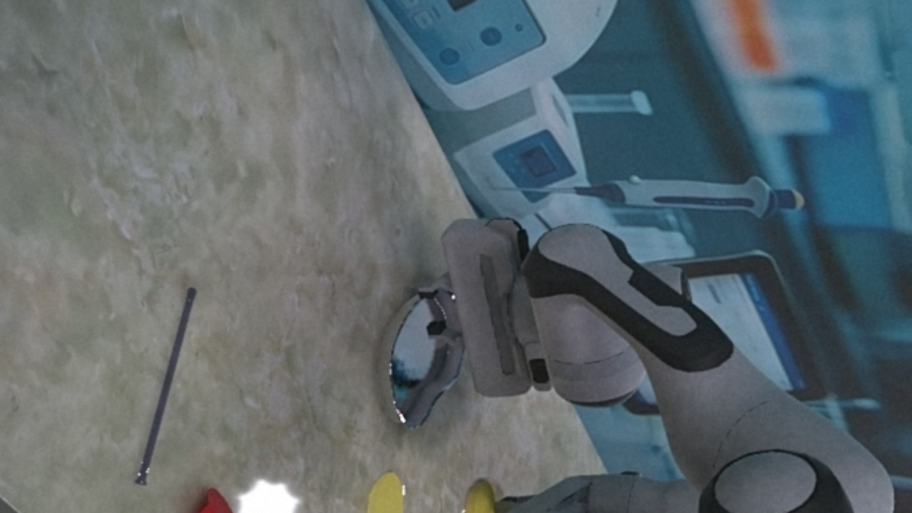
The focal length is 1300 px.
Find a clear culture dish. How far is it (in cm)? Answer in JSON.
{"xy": [474, 492], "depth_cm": 143.5}
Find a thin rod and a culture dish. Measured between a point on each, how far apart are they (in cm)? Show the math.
Thin rod: pixel (192, 293), depth ≈ 110.9 cm
Culture dish: pixel (389, 500), depth ≈ 142.4 cm
Gap across the image ≈ 28.4 cm
Depth gap = 142.4 − 110.9 = 31.5 cm
Distance = √(gap across the image² + depth gap²) = √(28.4² + 31.5²) = 42.4 cm
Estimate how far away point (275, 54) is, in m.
1.241
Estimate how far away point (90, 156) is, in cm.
100.9
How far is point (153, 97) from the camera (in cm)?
107.8
